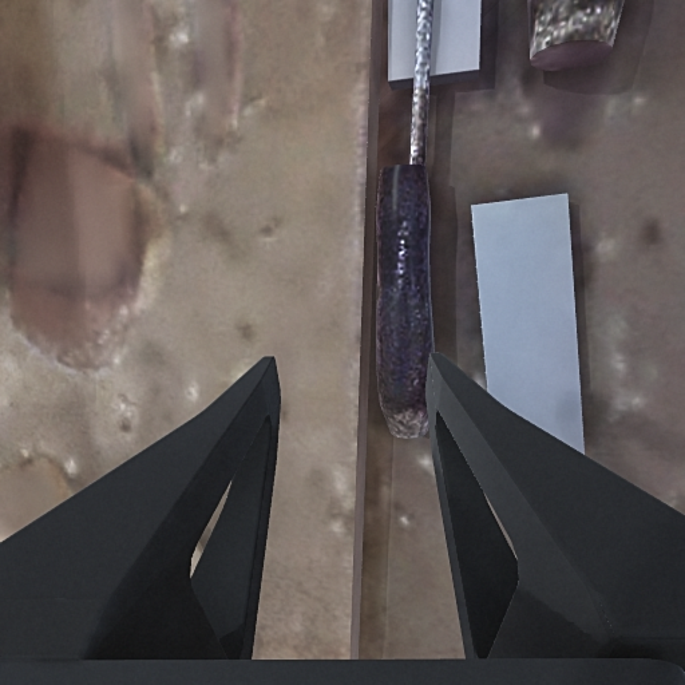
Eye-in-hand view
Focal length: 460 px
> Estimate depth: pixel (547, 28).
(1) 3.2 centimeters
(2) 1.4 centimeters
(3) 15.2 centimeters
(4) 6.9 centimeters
3
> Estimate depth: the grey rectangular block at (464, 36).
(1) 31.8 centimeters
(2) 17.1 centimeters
2
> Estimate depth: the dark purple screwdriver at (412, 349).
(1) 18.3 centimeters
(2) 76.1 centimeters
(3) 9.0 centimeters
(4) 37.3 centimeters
1
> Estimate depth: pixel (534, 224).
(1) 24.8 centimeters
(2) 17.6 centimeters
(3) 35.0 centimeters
2
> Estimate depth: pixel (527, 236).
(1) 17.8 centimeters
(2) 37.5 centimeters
1
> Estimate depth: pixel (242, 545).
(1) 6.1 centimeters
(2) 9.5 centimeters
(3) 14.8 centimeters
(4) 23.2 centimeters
2
